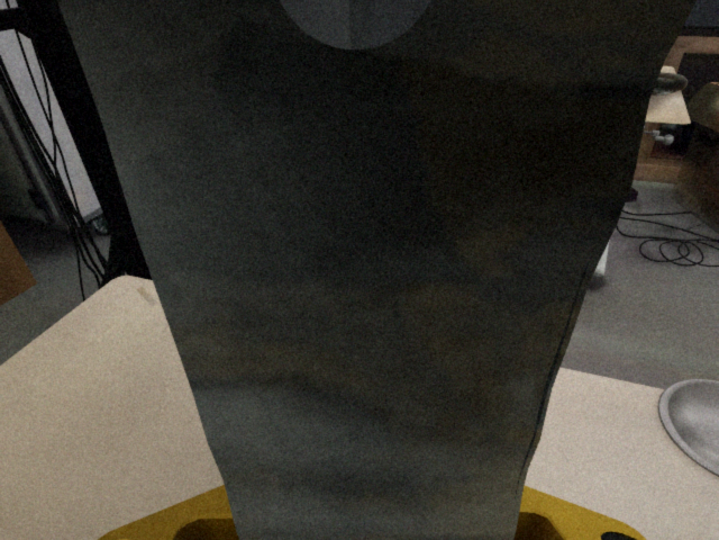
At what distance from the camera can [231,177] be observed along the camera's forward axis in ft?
0.061

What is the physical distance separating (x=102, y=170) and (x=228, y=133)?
163.6 cm

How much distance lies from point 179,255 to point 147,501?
0.589 metres

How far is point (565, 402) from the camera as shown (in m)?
0.584

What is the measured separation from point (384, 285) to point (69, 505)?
24.90 inches

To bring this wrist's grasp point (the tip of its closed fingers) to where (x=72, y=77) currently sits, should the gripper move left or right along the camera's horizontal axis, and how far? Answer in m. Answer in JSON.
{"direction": "left", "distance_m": 0.784}

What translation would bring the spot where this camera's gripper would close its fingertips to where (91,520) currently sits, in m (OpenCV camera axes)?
(-0.283, 0.223, 0.401)

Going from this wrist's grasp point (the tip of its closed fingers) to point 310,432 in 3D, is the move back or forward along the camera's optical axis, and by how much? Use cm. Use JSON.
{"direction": "back", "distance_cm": 6.3}

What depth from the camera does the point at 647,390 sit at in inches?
23.28

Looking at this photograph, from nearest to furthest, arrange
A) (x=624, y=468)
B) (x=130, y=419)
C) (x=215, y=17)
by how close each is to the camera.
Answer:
(x=215, y=17)
(x=624, y=468)
(x=130, y=419)

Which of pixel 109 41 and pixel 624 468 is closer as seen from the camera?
pixel 109 41

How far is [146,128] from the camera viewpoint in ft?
0.058

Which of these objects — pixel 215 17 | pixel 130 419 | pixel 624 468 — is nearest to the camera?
pixel 215 17

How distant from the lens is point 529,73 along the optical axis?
0.055 ft

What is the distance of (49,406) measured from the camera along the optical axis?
0.620m

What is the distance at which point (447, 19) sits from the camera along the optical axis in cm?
1.6

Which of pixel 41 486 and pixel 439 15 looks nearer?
pixel 439 15

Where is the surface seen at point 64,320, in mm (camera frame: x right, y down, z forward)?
(-481, 82, 765)

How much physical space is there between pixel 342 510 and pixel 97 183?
1677 millimetres

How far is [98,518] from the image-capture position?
0.494 meters

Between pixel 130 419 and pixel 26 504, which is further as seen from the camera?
pixel 130 419

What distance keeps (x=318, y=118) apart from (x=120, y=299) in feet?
2.906

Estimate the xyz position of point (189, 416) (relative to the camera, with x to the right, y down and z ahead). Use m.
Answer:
(-0.216, 0.186, 0.595)

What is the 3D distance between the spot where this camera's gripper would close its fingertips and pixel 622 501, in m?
0.512

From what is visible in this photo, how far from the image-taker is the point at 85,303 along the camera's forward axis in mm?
799

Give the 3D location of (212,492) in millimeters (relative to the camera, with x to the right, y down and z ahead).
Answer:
(-24, 36, 76)

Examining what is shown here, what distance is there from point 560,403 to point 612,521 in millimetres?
576
